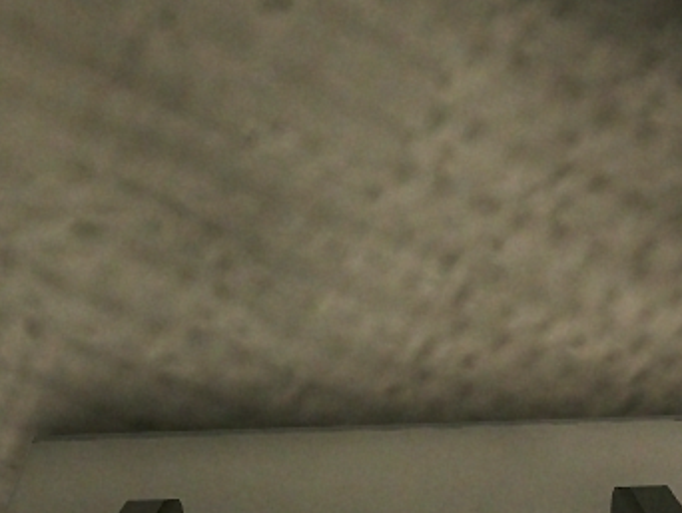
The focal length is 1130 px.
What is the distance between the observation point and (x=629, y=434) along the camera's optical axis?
0.200m

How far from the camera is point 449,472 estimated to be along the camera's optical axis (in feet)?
0.637

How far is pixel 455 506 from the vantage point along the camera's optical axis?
18.8 centimetres

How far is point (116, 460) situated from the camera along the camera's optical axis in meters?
0.202

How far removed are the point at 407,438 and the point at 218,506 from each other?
0.036 metres

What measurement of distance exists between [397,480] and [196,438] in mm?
38

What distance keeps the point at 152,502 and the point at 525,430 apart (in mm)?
78

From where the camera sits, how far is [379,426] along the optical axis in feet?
0.674

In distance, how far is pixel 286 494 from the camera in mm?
192

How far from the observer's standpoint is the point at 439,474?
194mm

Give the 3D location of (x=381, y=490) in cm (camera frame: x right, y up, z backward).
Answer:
(0.7, -4.0, -19.2)

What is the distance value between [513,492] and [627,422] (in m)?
0.028

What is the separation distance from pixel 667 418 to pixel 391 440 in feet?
0.165

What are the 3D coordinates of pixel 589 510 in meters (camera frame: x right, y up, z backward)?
(0.041, -0.042, -0.185)

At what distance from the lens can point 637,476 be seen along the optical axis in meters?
0.191

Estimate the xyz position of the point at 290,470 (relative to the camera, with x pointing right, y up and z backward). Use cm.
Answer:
(-0.9, -3.7, -19.7)

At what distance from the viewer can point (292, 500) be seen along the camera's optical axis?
0.191 meters

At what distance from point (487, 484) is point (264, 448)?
4.0 centimetres
